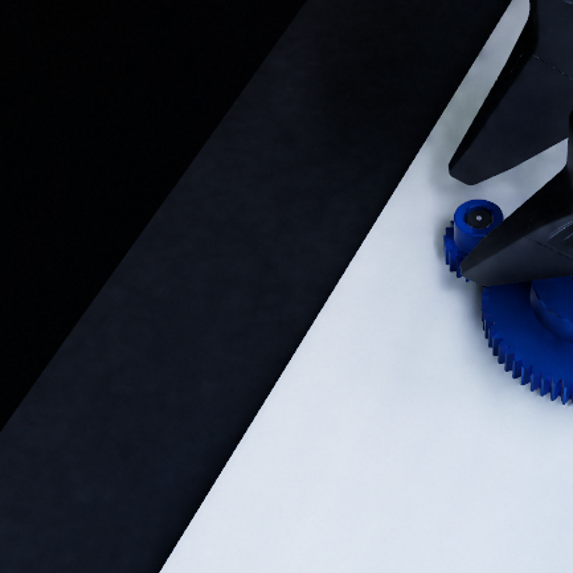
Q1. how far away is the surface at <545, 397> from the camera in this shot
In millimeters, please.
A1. 271

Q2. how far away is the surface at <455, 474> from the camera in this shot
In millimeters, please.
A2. 262

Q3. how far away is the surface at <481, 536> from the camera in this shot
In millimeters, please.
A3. 251

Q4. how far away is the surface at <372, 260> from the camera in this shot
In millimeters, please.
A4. 311

